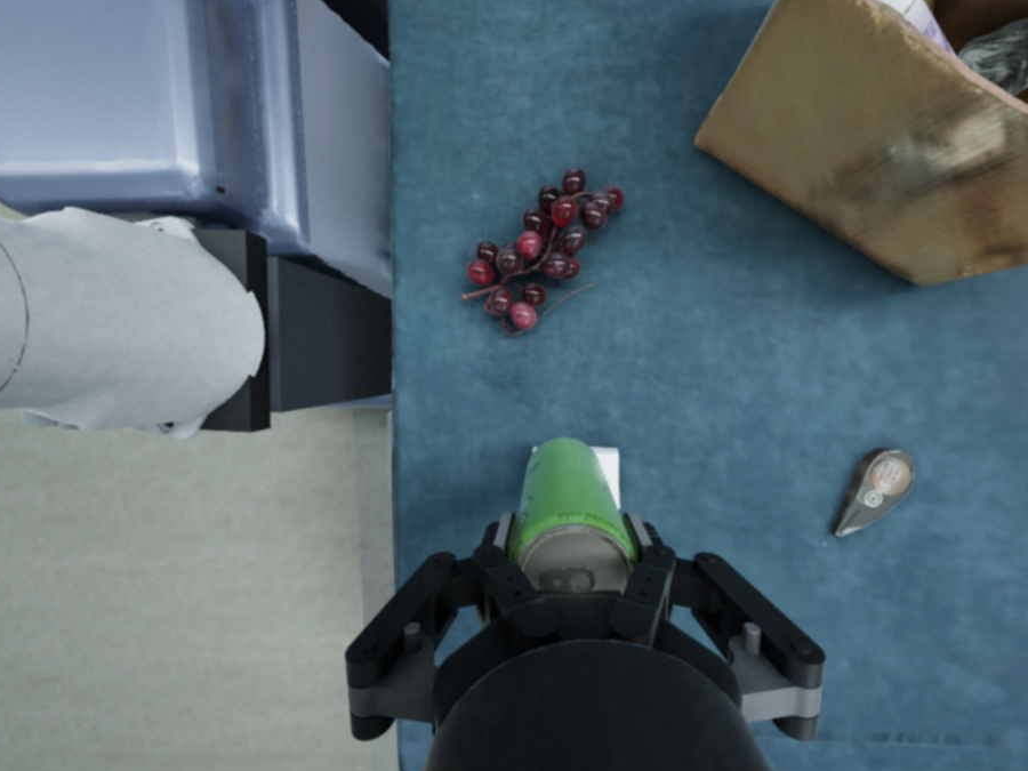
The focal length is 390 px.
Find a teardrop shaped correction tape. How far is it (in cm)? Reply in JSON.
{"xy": [884, 488], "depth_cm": 33.8}
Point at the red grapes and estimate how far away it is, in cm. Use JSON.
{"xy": [564, 214], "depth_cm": 29.1}
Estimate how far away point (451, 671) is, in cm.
10.7
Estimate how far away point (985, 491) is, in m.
0.35
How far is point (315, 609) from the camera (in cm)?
119.6
